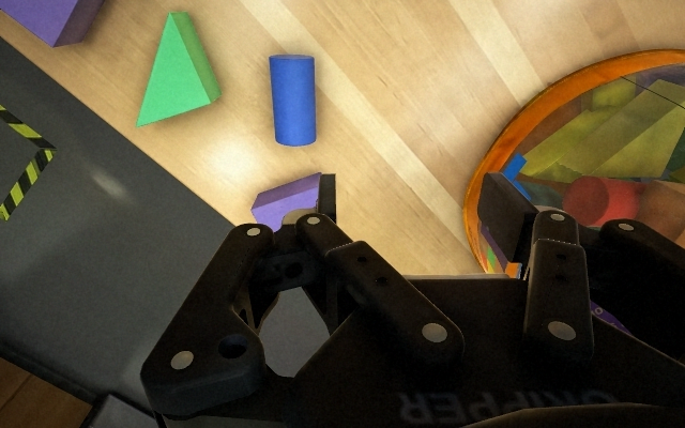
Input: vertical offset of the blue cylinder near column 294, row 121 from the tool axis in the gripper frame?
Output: Down: 2.0 centimetres
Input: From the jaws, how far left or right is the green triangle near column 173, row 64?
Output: Left: 16.6 centimetres
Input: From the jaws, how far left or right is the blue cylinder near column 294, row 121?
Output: Left: 6.8 centimetres
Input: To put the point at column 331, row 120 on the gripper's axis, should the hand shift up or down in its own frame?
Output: Down
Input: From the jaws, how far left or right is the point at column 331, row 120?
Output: Left: 3.7 centimetres
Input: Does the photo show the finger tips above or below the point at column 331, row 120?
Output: Below
